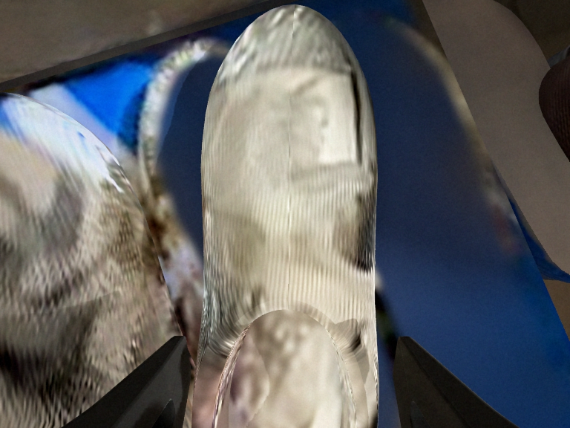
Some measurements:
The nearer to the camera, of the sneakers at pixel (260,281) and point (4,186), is the sneakers at pixel (260,281).
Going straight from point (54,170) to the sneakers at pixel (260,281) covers 10.6 cm.
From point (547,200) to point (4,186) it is 30.2 cm.
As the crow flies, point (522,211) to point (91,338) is 25.9 cm.
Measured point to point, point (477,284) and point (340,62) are 12.1 cm apart.
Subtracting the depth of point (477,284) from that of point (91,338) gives -6.3 cm.
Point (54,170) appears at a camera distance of 16.1 cm.
